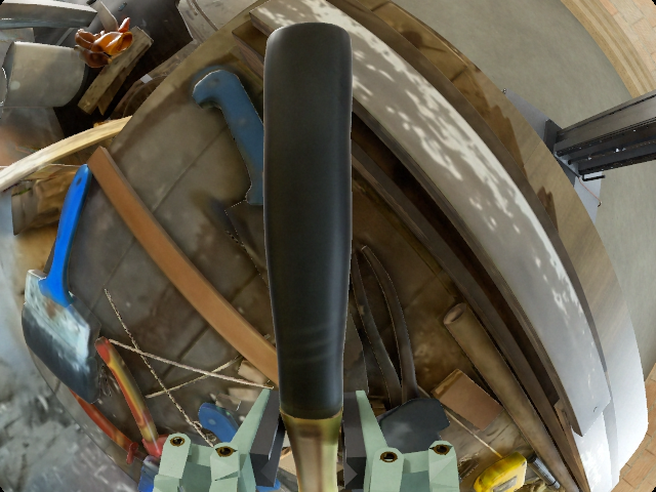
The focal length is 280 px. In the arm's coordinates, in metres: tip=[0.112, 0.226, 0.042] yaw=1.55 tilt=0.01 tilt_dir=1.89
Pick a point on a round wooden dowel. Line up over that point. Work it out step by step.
Round wooden dowel: pixel (465, 331)
Spot straight below the gripper: (316, 362)
Offset right in the image: about 0.108 m
Offset up in the image: about 0.023 m
Image right, in the arm's axes = (cos(yaw), sin(yaw)) = (cos(1.55), sin(1.55)) = (0.021, 1.000)
Image up, in the arm's axes = (-sin(yaw), cos(yaw)) = (-1.000, 0.021)
Move = offset right * image right + offset up * image up = 0.108 * (0.021, 1.000) + 0.023 * (-1.000, 0.021) = (-0.021, 0.108) m
New position = tip + move = (0.112, 0.226) + (-0.021, 0.108) = (0.091, 0.334) m
Distance to move = sqrt((-0.021)^2 + 0.108^2) = 0.110 m
Lined up before the move (within 0.02 m)? 0.110 >= 0.02, so no
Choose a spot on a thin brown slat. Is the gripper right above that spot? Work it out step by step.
Thin brown slat: pixel (199, 292)
Spot straight below the gripper: (316, 362)
Offset right in the image: about -0.084 m
Offset up in the image: about 0.051 m
Image right, in the arm's axes = (cos(yaw), sin(yaw)) = (cos(1.55), sin(1.55)) = (0.021, 1.000)
Image up, in the arm's axes = (-sin(yaw), cos(yaw)) = (-1.000, 0.021)
Move = offset right * image right + offset up * image up = -0.084 * (0.021, 1.000) + 0.051 * (-1.000, 0.021) = (-0.053, -0.083) m
New position = tip + move = (0.112, 0.226) + (-0.053, -0.083) = (0.059, 0.143) m
Distance to move = sqrt((-0.053)^2 + (-0.083)^2) = 0.098 m
Lined up (within 0.02 m)? 0.098 >= 0.02, so no
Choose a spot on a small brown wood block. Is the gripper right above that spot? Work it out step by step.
Small brown wood block: pixel (461, 401)
Spot straight below the gripper: (316, 362)
Offset right in the image: about 0.118 m
Offset up in the image: about -0.042 m
Image right, in the arm's axes = (cos(yaw), sin(yaw)) = (cos(1.55), sin(1.55)) = (0.021, 1.000)
Image up, in the arm's axes = (-sin(yaw), cos(yaw)) = (-1.000, 0.021)
Move = offset right * image right + offset up * image up = 0.118 * (0.021, 1.000) + (-0.042) * (-1.000, 0.021) = (0.044, 0.117) m
New position = tip + move = (0.112, 0.226) + (0.044, 0.117) = (0.156, 0.343) m
Distance to move = sqrt(0.044^2 + 0.117^2) = 0.125 m
Lined up (within 0.02 m)? 0.125 >= 0.02, so no
